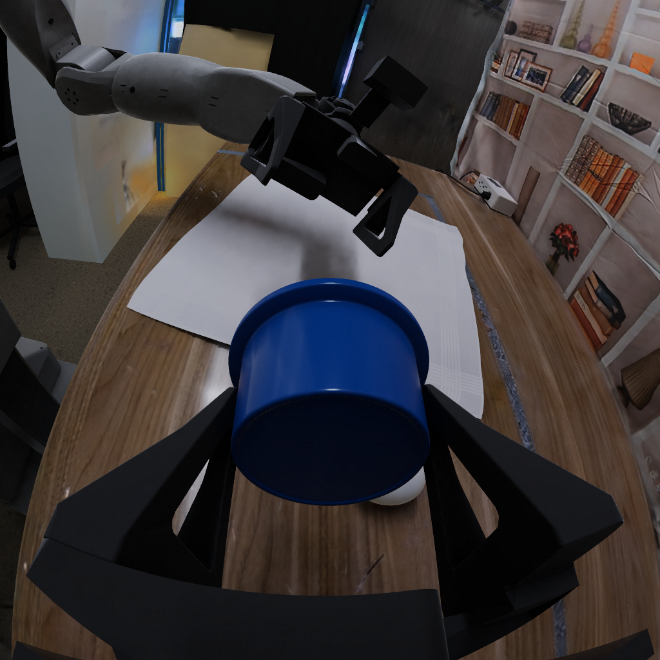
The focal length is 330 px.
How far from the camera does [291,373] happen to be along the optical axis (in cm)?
8.6

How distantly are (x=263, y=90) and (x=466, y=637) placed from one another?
42.8 cm

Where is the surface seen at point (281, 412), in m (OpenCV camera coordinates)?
(-0.013, 0.022, 0.085)

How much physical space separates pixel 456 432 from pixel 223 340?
0.833 ft

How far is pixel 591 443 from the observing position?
1.078 feet

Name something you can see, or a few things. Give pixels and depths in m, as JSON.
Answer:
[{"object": "white power strip box", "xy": [503, 198], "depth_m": 0.706}]

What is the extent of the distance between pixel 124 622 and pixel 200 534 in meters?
0.058

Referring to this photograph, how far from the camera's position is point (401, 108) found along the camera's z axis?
0.225m

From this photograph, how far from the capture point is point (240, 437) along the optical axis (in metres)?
0.090

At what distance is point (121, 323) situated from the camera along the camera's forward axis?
285mm

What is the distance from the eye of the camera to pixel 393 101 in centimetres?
21.9

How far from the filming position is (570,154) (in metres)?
0.506

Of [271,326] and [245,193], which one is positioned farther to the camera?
[245,193]

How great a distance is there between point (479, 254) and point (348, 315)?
0.534m

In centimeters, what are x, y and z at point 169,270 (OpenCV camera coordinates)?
(-18.4, -6.8, 34.4)

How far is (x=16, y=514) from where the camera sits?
0.634 metres

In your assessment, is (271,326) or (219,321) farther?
(219,321)

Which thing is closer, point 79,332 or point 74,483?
point 74,483
